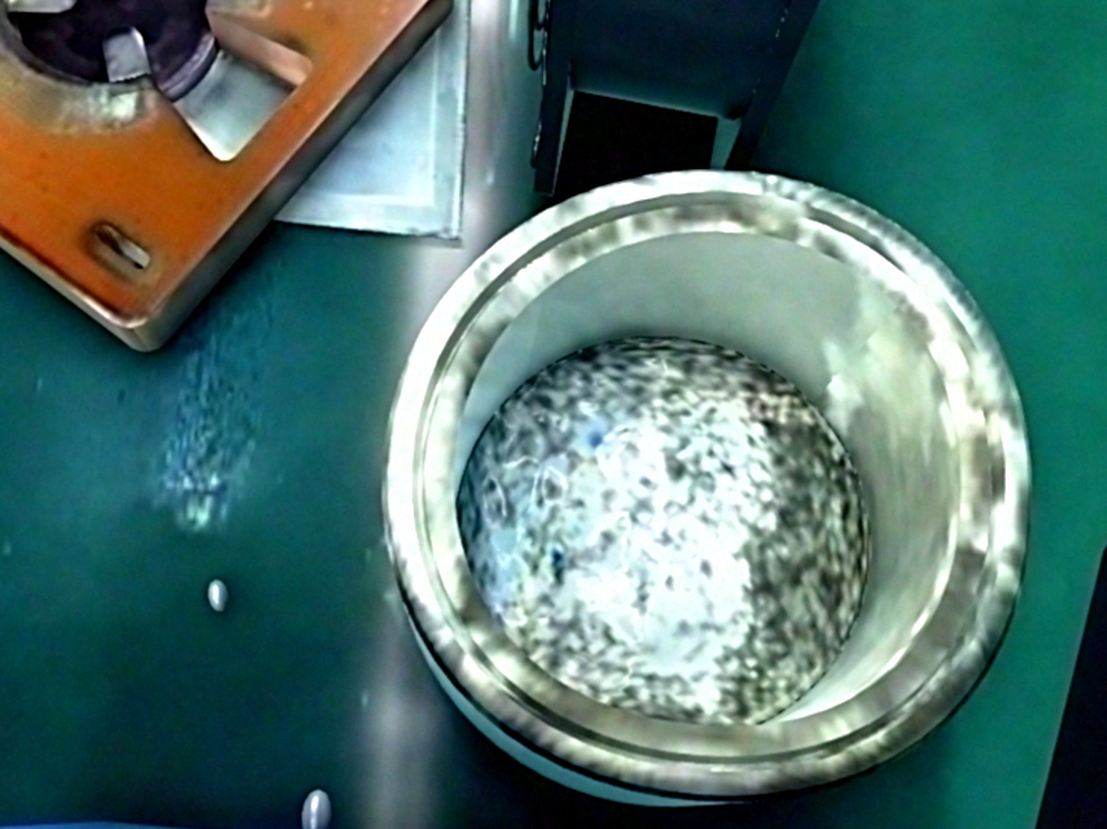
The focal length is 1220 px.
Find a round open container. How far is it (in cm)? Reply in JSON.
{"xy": [778, 455], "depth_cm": 23.5}
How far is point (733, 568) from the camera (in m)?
0.225
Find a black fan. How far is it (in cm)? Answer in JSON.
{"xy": [671, 2], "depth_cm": 18.6}
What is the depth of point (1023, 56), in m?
0.265
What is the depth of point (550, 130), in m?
0.227
